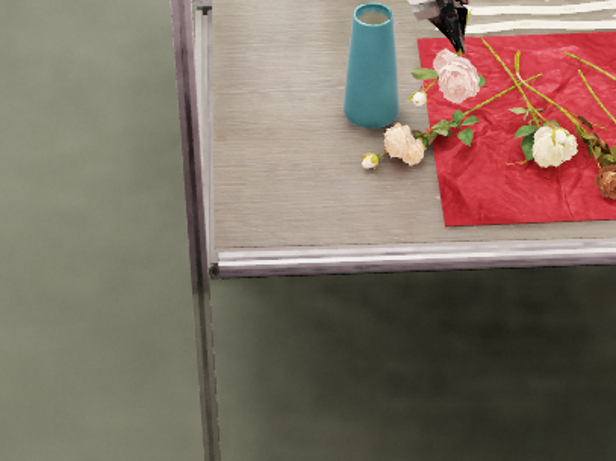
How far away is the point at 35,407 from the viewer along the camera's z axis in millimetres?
4069

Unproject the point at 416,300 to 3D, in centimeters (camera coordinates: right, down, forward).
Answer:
(23.8, 15.2, 428.6)

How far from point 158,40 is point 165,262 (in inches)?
31.81

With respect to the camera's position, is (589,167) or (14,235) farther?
(14,235)

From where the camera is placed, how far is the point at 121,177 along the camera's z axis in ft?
15.04

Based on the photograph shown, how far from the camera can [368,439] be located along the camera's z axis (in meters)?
4.00

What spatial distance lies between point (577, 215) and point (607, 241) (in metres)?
0.07

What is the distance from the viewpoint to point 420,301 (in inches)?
168.61

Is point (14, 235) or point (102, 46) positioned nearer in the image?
point (14, 235)

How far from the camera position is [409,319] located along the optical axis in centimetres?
424.3

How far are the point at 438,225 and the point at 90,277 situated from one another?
4.019 ft

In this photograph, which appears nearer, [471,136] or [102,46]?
[471,136]

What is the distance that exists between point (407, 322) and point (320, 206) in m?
0.90

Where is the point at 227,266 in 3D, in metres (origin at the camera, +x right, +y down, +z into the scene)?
(-0.135, 0.061, 3.303)

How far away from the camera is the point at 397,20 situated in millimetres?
3770

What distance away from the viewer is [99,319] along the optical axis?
4251mm

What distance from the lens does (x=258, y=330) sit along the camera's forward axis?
4.22m
